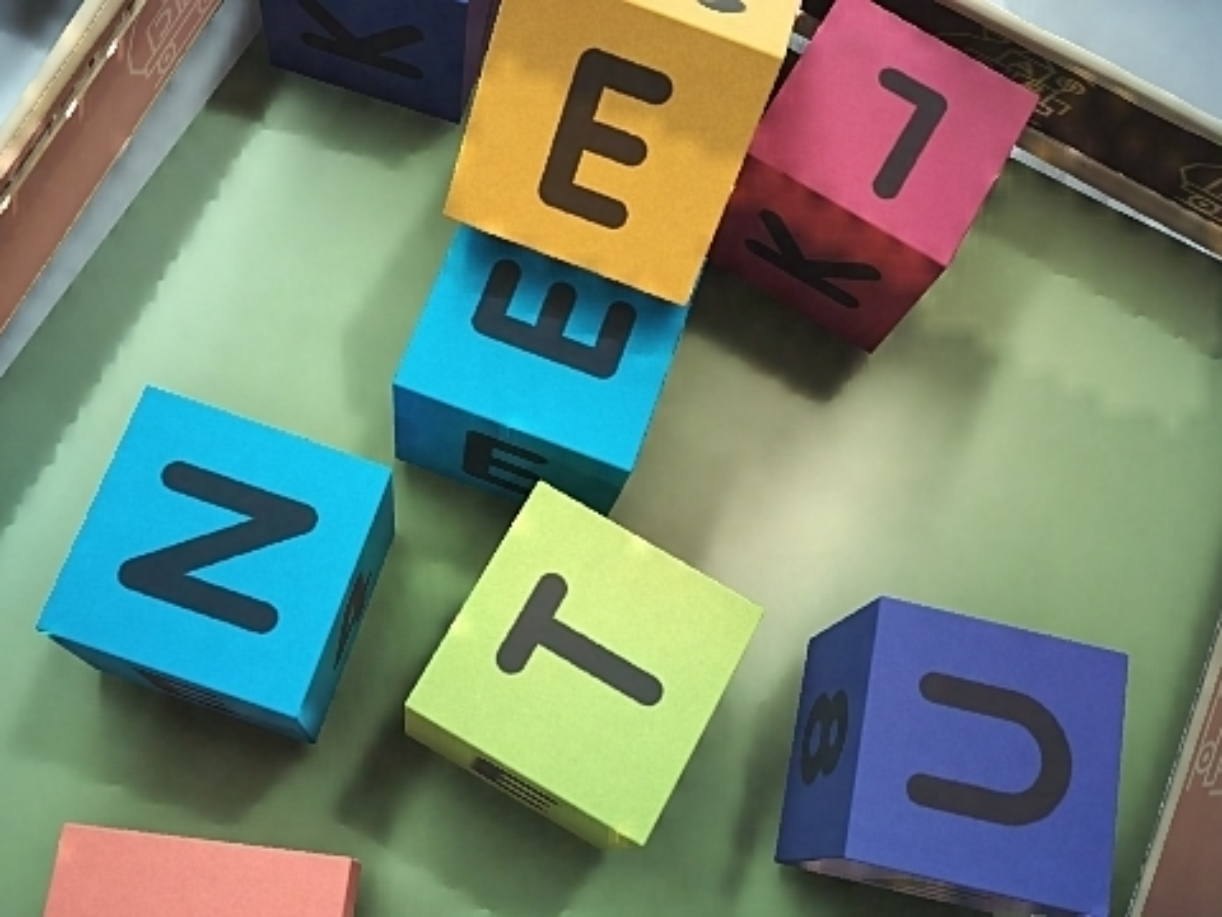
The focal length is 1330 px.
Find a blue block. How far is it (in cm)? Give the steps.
Position in the image: (248, 543)
Edge pixels: (88, 512), (363, 612)
Apparent span = √((363 − 88)² + (612 − 512)²) = 293 px
True span ≈ 5.8 cm
Distance from the camera = focal length × true span / apparent span = 1330 × 5.8 / 293 = 26.3 cm
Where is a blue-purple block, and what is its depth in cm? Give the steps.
Position in the image: (966, 732)
Edge pixels: (794, 731), (1119, 783)
Apparent span = √((1119 − 794)² + (783 − 731)²) = 329 px
True span ≈ 6.5 cm
Distance from the camera = focal length × true span / apparent span = 1330 × 6.5 / 329 = 26.3 cm
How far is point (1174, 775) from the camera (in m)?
0.295
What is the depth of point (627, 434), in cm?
25.8
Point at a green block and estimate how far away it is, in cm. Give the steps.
Position in the image: (614, 694)
Edge pixels: (464, 603), (699, 739)
Apparent span = √((699 − 464)² + (739 − 603)²) = 272 px
True span ≈ 4.9 cm
Distance from the camera = focal length × true span / apparent span = 1330 × 4.9 / 272 = 24.0 cm
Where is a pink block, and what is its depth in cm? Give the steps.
Position in the image: (846, 177)
Edge pixels: (789, 307), (939, 40)
Apparent span = √((939 − 789)² + (307 − 40)²) = 306 px
True span ≈ 6.8 cm
Distance from the camera = focal length × true span / apparent span = 1330 × 6.8 / 306 = 29.6 cm
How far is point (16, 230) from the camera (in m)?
0.286
